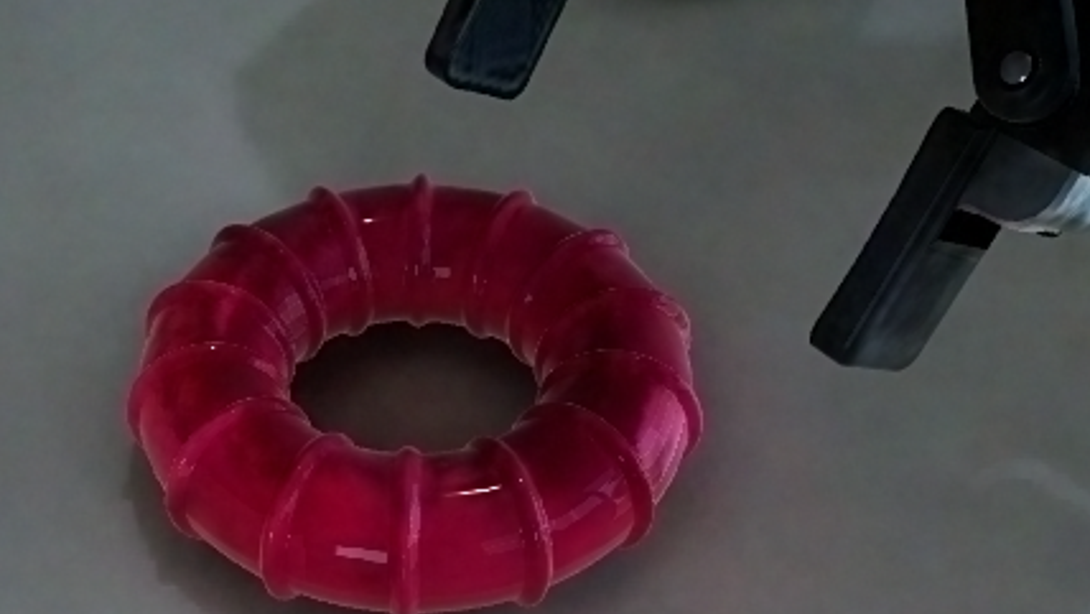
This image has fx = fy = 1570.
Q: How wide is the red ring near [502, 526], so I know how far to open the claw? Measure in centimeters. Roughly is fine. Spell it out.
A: nine centimetres
